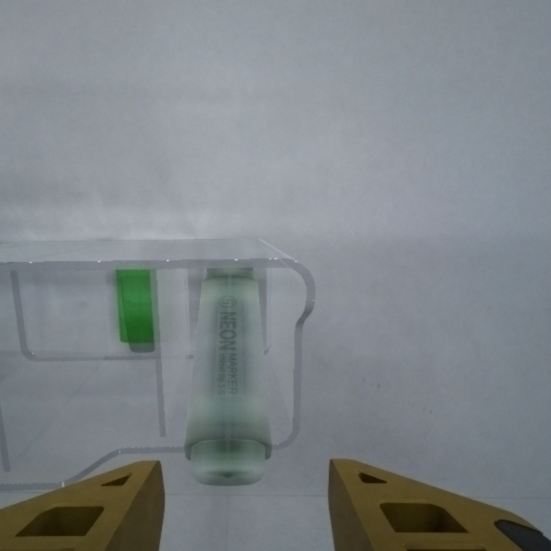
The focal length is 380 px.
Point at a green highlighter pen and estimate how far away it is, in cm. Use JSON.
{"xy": [225, 340], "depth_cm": 13.2}
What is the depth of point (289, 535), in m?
0.226
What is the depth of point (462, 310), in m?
0.200
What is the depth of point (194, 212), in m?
0.186
